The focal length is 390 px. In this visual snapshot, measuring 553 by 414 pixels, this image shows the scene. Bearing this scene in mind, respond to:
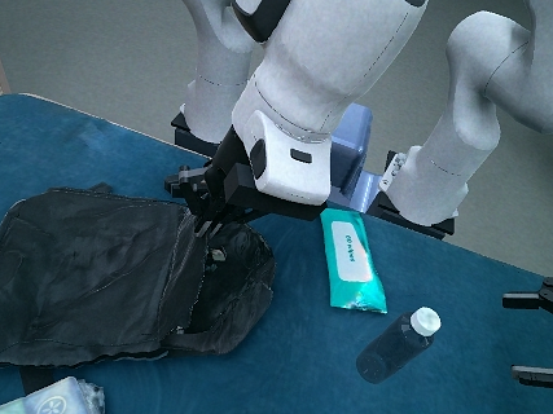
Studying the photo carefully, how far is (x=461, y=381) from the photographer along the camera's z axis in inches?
25.62

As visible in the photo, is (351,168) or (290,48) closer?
(290,48)

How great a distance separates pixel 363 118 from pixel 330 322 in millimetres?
574

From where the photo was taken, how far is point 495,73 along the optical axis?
0.636 meters

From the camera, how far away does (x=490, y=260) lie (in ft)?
2.759

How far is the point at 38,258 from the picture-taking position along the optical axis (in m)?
0.564

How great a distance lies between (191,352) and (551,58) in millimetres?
656

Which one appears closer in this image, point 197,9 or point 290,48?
point 290,48

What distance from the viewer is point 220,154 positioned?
1.268 feet

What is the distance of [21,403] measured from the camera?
46.0 centimetres

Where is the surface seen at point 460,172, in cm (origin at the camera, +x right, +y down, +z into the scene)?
(35.0, -6.6, 76.4)

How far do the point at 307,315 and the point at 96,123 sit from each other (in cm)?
60.0

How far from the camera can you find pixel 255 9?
12.34 inches

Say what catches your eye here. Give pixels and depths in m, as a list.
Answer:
- clear plastic bottle [396, 340]: 0.520 m
- black backpack [80, 294]: 0.566 m

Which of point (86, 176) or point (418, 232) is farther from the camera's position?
point (418, 232)

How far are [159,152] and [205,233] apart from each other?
16.39 inches

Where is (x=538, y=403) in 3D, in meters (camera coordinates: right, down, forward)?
(0.426, 0.319, 0.656)

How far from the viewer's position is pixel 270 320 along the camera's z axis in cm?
64.3
